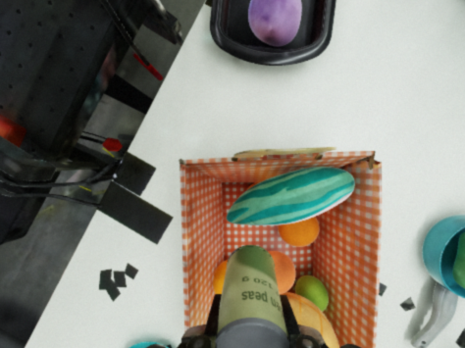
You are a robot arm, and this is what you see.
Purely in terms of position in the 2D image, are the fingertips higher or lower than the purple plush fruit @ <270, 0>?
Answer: Lower.
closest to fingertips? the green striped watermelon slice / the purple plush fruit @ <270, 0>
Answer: The green striped watermelon slice.
